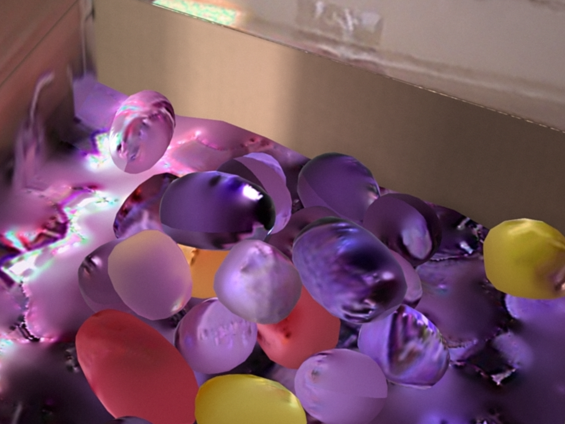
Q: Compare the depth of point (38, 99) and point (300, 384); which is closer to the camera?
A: Point (300, 384)
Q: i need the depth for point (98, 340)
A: 18.6 inches
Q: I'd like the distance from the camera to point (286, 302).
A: 18.4 inches
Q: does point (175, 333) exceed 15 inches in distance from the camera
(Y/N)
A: Y
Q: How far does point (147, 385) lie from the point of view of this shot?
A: 17.9 inches
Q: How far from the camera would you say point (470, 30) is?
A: 21.8 inches
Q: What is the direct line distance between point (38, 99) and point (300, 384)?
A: 8.5 inches
